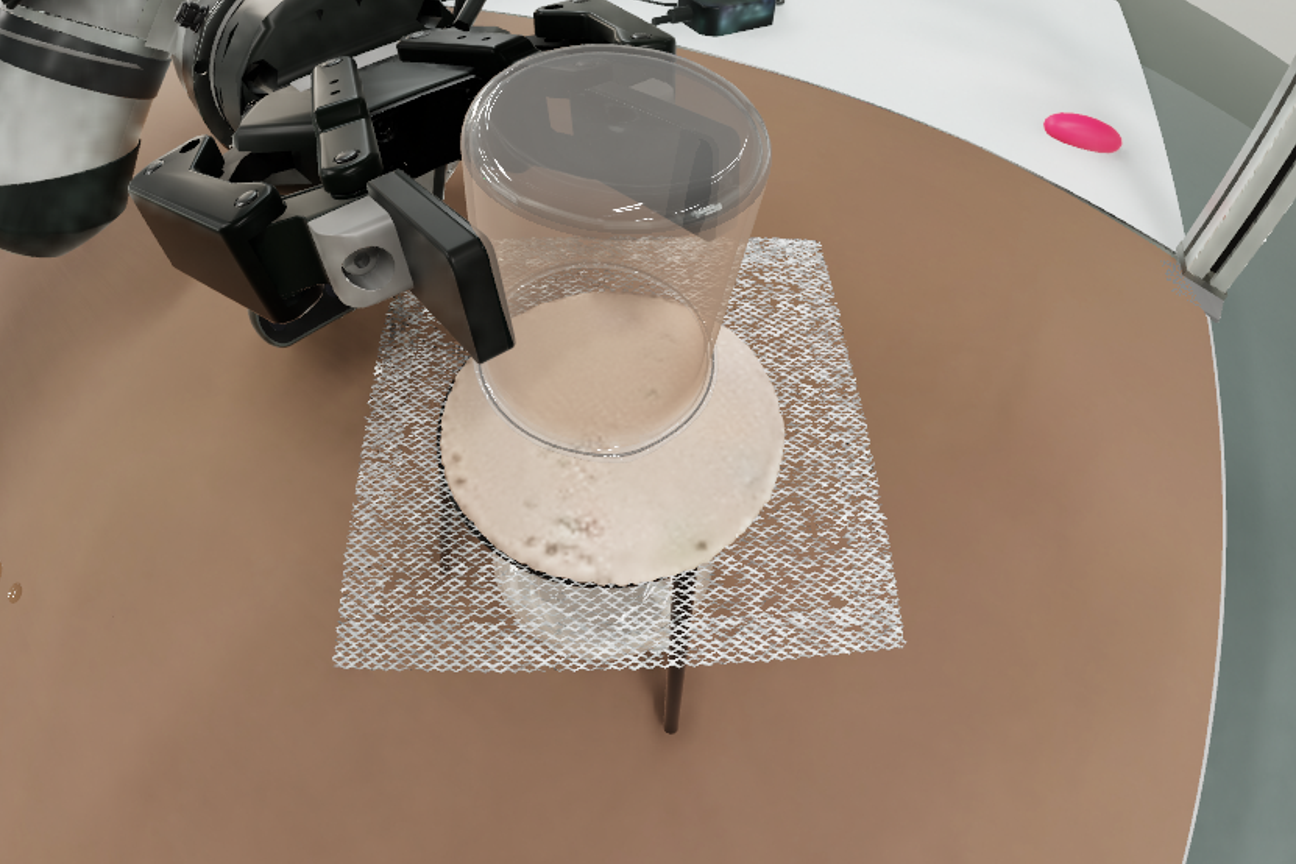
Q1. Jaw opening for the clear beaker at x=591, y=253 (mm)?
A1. 40 millimeters

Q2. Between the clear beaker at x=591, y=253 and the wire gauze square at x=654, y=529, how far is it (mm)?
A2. 78 millimeters

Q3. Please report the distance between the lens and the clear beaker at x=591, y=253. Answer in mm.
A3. 83 millimeters

